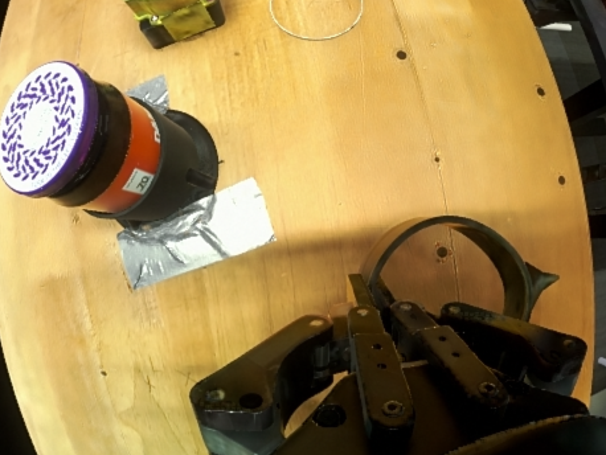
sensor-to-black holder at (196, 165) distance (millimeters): 243
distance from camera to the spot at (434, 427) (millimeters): 71
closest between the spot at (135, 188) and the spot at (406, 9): spot at (135, 188)
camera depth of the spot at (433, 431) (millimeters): 70
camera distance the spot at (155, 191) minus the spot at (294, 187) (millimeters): -57
